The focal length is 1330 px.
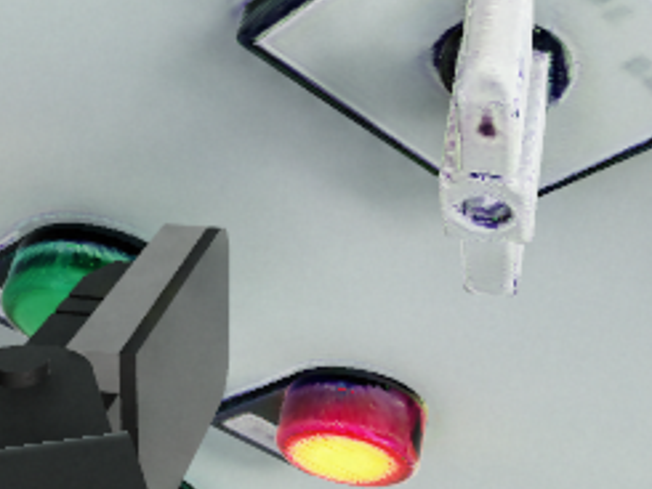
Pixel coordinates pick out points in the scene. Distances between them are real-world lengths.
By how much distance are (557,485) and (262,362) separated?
7.5cm

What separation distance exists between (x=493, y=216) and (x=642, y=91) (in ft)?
0.094

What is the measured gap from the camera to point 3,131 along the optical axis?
218 millimetres

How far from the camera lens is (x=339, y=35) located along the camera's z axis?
174 millimetres

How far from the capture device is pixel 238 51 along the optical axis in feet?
0.626

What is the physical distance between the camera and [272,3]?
174mm

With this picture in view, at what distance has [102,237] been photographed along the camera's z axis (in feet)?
0.768

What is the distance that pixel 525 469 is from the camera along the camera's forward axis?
0.292 m

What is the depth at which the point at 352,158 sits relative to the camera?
0.207 metres

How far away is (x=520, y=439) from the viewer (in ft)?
0.919

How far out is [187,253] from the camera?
14.5cm

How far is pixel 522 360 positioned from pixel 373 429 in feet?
0.104

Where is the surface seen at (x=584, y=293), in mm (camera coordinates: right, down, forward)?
(45, 9, 228)

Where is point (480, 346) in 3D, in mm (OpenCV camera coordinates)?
(29, 19, 250)

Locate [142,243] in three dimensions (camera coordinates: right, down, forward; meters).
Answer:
(-0.032, 0.000, 0.238)
